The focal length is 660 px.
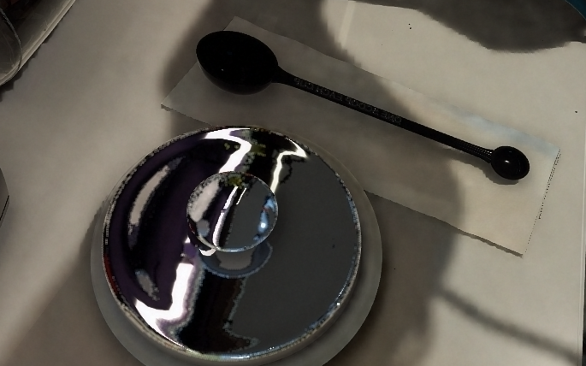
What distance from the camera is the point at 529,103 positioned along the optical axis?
42.2 centimetres

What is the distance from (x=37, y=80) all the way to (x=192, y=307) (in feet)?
0.631

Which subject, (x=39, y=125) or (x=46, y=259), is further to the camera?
(x=39, y=125)

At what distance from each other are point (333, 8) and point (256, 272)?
0.217 metres

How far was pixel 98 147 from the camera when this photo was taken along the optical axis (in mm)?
389

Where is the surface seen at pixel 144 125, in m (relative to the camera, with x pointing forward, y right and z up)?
(0.399, -0.089, 0.035)

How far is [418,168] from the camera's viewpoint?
39.1cm

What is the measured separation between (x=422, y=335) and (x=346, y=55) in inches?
7.46

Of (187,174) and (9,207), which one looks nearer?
(187,174)

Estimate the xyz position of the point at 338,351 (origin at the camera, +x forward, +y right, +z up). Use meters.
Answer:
(0.322, 0.022, -0.082)

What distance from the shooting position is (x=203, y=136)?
1.174ft

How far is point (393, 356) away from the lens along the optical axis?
337 mm

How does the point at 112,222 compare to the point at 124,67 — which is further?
the point at 124,67

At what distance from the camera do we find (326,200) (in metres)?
0.342

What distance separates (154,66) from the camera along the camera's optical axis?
421 mm

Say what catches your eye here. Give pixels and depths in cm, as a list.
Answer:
- black long spoon (217,51): 41.0 cm
- silver round lid (215,259): 32.0 cm

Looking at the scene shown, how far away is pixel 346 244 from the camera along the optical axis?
1.085ft

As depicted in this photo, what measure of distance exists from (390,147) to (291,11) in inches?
4.88
